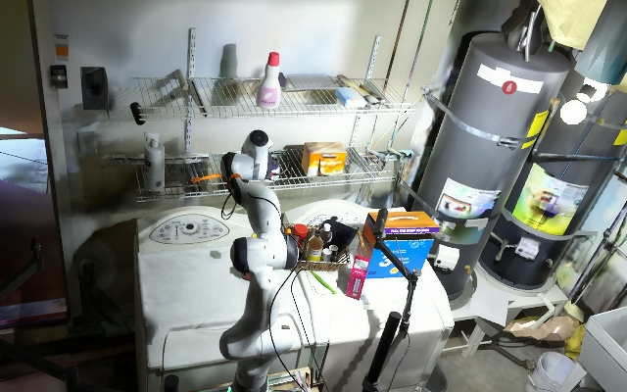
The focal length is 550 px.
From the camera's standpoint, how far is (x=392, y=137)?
3.003m

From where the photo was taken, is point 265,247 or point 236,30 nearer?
point 265,247

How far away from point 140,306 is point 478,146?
5.521 feet

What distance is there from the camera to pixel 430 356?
264.4 cm

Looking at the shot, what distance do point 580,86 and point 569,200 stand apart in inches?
24.98

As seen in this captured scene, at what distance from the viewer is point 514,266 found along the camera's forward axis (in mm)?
3340

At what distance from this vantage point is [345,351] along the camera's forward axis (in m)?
2.399

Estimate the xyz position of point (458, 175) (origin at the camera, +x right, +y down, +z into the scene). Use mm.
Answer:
(721, -100, 2747)

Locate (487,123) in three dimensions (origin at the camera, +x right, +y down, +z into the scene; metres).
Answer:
(0.807, -0.334, 2.553)

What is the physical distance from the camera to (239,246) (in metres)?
1.703

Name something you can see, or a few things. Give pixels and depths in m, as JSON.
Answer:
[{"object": "light blue block", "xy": [357, 98], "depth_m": 2.409}, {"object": "ribbed plastic strip", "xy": [180, 158], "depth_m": 2.492}, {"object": "white bottle", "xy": [150, 174], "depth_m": 2.260}, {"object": "orange cardboard box", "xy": [321, 164], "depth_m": 2.550}]

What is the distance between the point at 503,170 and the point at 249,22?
1.389 m

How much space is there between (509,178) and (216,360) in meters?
1.656

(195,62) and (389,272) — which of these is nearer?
(195,62)

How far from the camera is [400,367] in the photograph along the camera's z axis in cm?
260.7

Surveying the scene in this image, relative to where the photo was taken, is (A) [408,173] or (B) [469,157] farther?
(A) [408,173]

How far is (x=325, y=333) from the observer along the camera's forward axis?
233.5 cm

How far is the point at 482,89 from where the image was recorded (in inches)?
98.50
